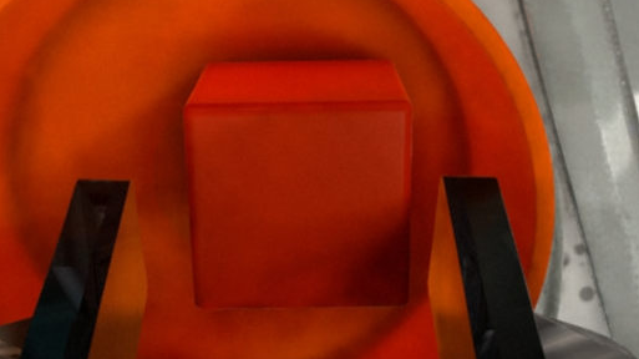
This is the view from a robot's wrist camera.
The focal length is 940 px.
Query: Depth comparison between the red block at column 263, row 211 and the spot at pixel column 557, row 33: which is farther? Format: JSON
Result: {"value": "spot at pixel column 557, row 33"}
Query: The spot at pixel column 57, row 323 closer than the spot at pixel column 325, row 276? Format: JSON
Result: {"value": true}
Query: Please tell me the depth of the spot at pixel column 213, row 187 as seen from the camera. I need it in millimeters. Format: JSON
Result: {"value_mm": 124}
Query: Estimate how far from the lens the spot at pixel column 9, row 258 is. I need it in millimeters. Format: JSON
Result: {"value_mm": 149}
